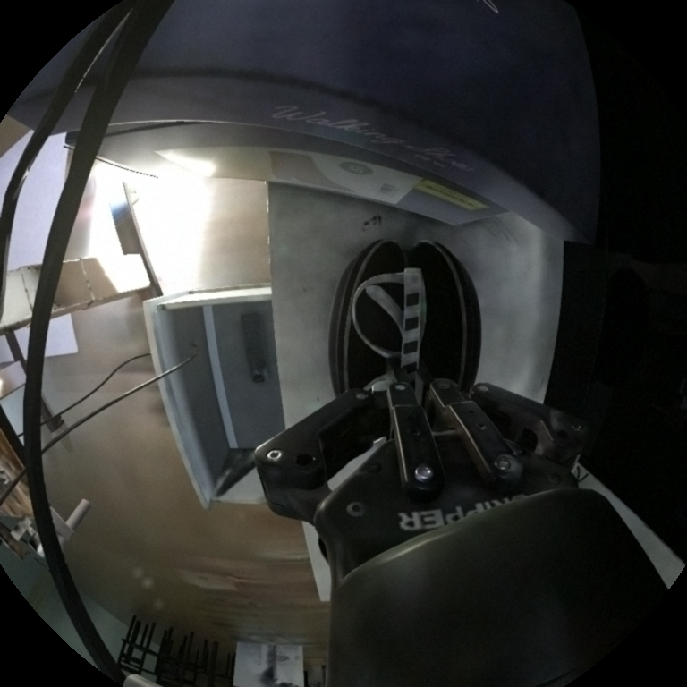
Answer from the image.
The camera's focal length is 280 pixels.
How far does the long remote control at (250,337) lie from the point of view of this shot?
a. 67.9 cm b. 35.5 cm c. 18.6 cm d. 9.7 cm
a.
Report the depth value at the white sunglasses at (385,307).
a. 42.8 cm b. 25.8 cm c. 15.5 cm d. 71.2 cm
c.
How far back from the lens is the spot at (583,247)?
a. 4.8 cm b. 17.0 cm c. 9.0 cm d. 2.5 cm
b.
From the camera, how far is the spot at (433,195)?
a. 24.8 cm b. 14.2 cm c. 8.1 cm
b.
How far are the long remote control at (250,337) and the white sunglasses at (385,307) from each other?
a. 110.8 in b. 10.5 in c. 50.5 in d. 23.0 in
d.
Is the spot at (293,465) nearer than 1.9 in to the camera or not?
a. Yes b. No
b.
